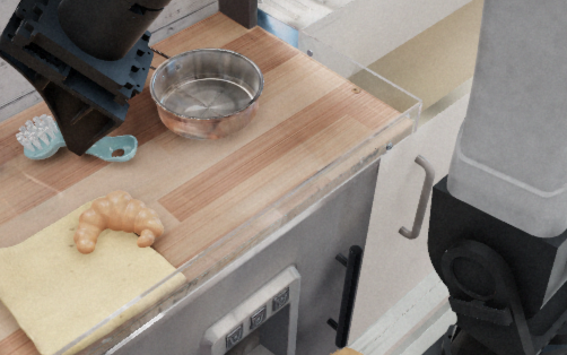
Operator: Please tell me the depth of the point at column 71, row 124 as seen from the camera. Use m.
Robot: 0.541
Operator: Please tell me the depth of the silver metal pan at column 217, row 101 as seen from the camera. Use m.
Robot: 0.635
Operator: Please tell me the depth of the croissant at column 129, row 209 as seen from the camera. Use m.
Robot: 0.512
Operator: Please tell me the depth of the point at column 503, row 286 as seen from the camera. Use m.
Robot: 0.332
